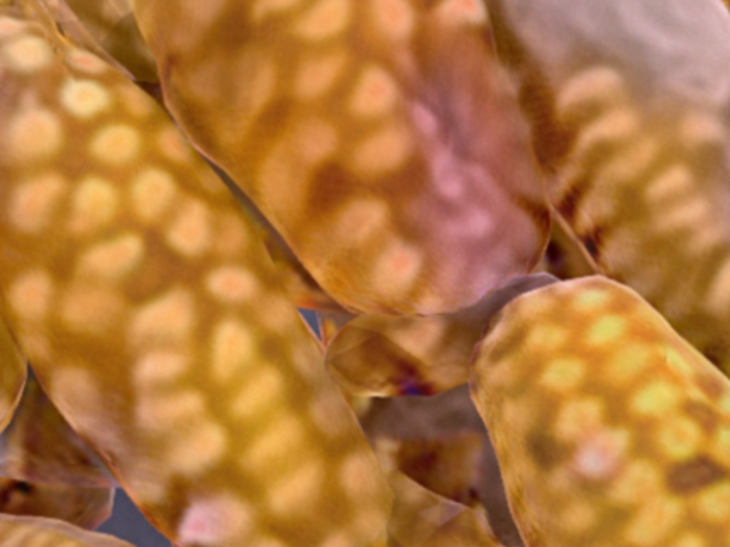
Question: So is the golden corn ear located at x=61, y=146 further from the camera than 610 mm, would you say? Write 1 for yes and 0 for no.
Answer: 0

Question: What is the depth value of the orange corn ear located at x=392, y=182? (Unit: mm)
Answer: ~242 mm.

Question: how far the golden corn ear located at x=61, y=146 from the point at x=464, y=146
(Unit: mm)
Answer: ~45 mm.

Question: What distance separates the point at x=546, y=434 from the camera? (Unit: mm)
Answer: ~223 mm.

